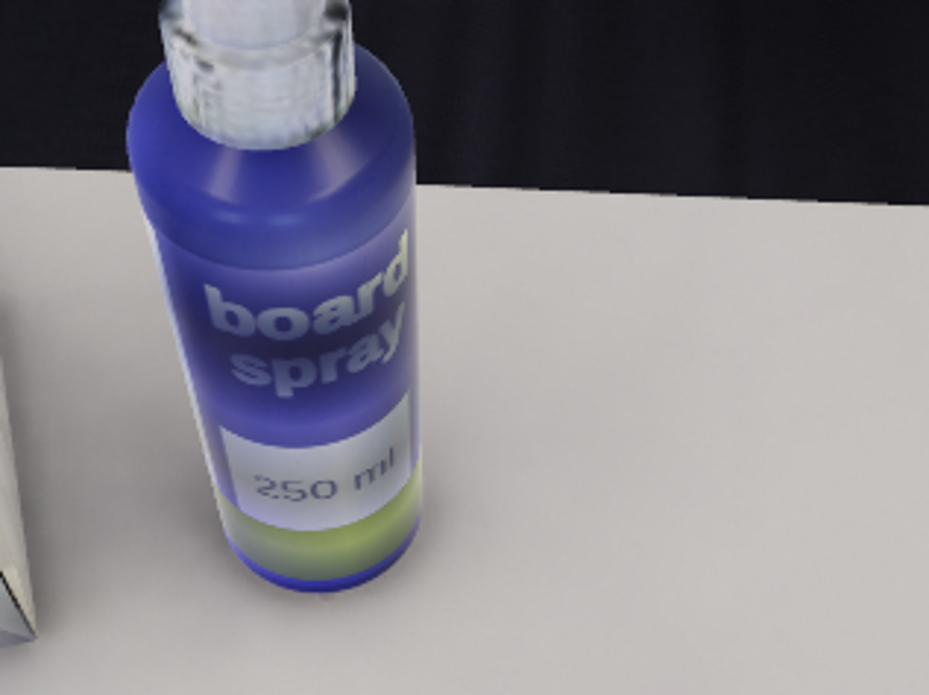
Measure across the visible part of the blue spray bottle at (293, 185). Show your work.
Physical span ≈ 4.8 cm
Endpoints: (146, 222), (415, 155)
Span in pixels = sqrt((415 - 146)^2 + (222 - 155)^2) = 277 px
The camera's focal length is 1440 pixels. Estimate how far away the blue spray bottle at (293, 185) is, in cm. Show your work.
Distance = focal length * physical span / span in pixels = 1440 * 4.8 / 277 = 25.0 cm
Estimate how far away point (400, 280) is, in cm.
27.1
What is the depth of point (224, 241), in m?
0.242
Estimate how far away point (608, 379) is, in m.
0.392
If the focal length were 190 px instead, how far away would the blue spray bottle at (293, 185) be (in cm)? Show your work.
Distance = focal length * physical span / span in pixels = 190 * 4.8 / 277 = 3.3 cm
